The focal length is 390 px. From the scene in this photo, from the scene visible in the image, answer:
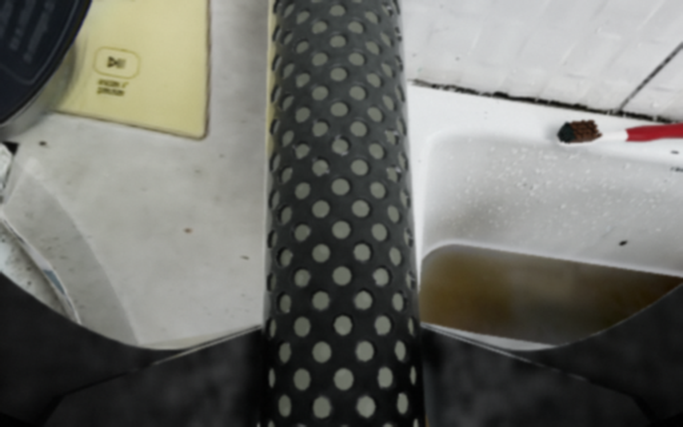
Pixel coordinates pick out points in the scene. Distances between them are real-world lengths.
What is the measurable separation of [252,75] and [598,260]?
0.463 m

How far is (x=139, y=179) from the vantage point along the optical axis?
0.680ft

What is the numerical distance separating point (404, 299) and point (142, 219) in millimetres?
157

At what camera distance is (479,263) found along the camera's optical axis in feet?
1.531

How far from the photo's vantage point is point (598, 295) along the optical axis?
1.511ft

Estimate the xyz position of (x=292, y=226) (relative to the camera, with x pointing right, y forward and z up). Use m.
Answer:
(-0.013, 0.101, -0.003)

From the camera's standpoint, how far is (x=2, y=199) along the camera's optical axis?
220 mm

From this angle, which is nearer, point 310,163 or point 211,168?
point 310,163

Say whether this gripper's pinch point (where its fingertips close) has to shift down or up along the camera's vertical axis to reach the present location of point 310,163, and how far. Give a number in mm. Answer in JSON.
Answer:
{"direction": "up", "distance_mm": 52}

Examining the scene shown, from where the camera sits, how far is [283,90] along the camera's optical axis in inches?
4.59

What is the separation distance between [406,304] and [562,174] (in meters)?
0.311

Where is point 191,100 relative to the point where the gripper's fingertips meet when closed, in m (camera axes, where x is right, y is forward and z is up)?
(-0.084, 0.096, 0.102)

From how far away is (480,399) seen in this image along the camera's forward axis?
0.225ft

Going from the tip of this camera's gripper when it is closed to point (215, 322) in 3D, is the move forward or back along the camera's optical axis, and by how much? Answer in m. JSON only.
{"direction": "forward", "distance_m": 0.063}

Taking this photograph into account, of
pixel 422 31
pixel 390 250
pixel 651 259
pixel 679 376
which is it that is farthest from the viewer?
pixel 651 259

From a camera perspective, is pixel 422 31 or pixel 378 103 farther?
pixel 422 31

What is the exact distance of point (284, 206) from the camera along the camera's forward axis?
10.5cm

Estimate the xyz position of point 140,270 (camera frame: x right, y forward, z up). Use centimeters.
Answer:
(-9.9, 19.1, -2.8)

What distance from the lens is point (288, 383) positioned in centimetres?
9.0

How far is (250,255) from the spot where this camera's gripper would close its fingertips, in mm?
93

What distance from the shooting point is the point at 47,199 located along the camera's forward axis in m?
0.205

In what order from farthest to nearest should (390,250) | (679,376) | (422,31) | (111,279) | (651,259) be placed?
(651,259)
(422,31)
(111,279)
(390,250)
(679,376)

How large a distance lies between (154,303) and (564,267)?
46.3 centimetres

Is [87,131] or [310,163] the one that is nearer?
[310,163]

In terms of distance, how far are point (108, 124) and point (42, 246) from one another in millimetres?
72

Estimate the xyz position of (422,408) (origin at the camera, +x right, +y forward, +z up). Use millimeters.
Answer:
(20, 96, -48)

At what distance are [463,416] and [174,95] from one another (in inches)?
8.42
